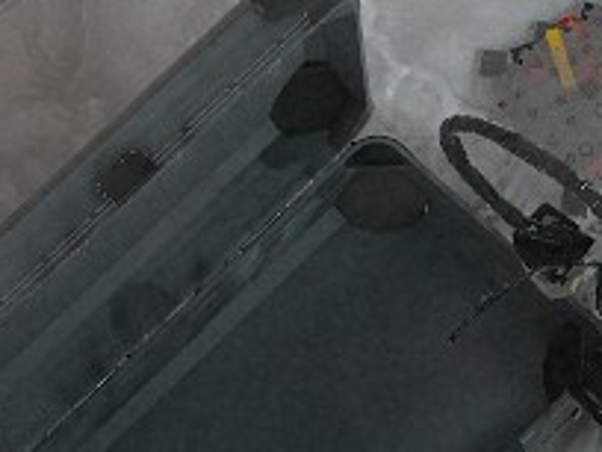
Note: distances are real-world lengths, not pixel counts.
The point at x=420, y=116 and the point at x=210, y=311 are 0.19 m apart.
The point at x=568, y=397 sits 2.09 m from the camera.
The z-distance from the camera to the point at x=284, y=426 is 2.23 m.
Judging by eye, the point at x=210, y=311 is 2.24 m from the camera.
